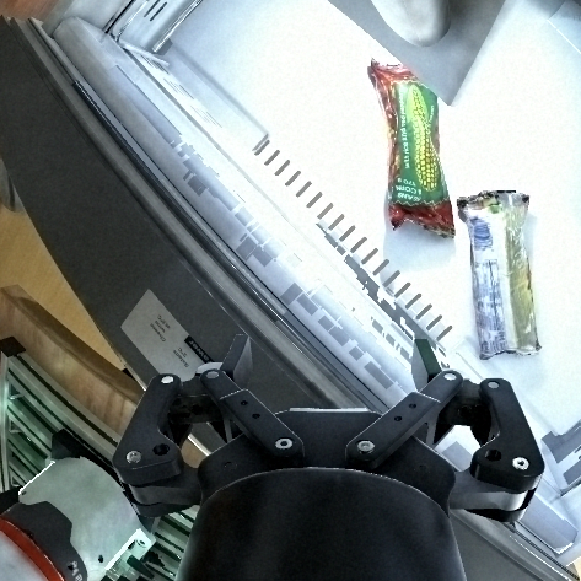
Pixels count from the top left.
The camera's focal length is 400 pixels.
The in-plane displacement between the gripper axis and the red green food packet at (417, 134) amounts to 2.8 inches to the right and 4.5 inches up.
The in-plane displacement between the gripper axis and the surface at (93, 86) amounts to 8.7 inches to the left and 6.8 inches up.
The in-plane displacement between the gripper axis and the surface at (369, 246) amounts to 1.3 inches to the right and 0.1 inches up.
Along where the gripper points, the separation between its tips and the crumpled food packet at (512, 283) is 4.8 inches.
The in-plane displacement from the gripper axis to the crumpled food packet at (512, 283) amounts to 6.4 inches to the right and 0.5 inches down.
